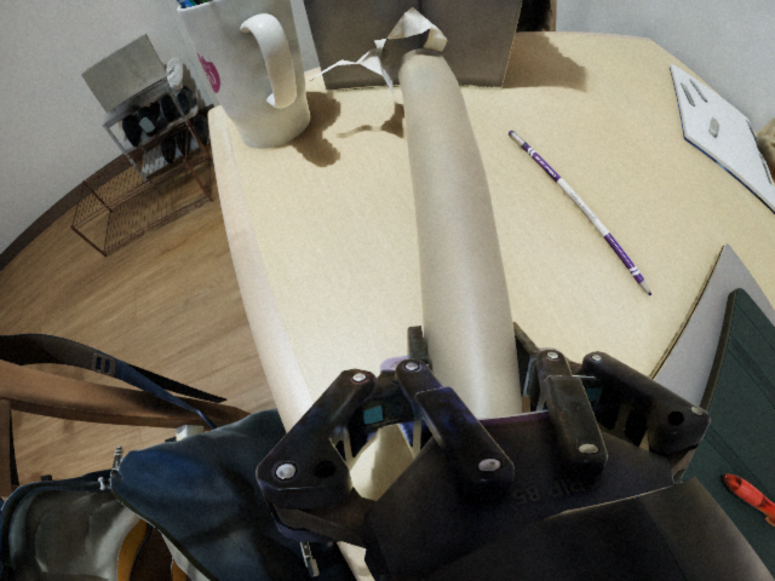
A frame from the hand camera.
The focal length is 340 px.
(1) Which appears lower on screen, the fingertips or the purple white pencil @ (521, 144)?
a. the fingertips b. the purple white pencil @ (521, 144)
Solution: a
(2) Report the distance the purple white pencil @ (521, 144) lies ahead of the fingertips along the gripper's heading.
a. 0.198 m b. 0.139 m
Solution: b
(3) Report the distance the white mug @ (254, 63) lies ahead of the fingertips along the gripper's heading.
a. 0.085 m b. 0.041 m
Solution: a
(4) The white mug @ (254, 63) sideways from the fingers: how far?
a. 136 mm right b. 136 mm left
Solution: b
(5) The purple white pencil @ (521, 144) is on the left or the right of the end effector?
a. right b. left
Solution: a
